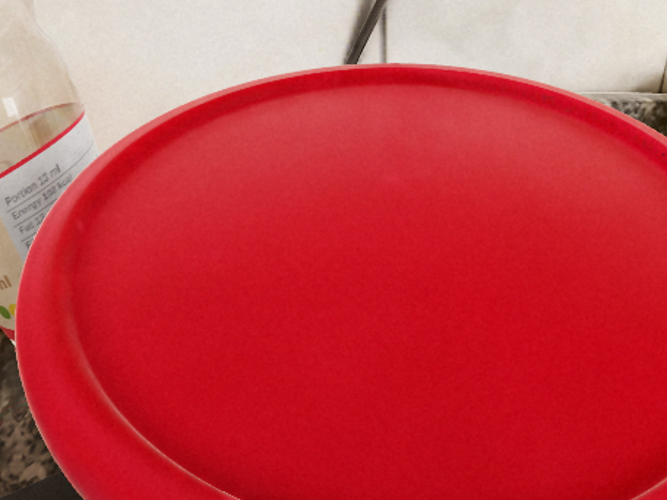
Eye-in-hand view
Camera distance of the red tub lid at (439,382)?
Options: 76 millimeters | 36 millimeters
36 millimeters
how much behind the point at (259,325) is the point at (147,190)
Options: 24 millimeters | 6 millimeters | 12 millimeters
24 millimeters
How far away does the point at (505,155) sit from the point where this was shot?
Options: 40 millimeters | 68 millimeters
68 millimeters
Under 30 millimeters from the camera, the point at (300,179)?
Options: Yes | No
No
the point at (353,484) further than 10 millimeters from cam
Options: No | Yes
Yes
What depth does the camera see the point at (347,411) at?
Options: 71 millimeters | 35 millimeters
35 millimeters
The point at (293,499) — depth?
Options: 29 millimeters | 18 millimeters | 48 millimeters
29 millimeters
